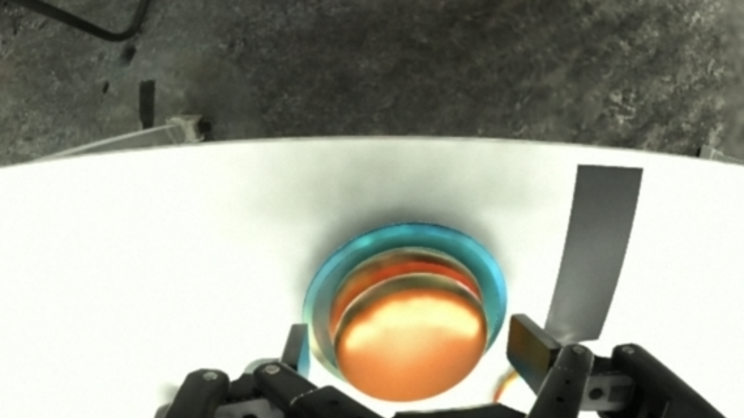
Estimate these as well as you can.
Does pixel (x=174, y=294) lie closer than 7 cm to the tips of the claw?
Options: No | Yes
No
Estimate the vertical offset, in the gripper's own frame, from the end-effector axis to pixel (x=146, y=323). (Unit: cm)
down by 1.2 cm
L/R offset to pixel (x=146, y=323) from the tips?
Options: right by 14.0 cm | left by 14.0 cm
left by 14.0 cm
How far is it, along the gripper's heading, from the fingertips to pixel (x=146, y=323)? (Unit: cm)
2.2 cm
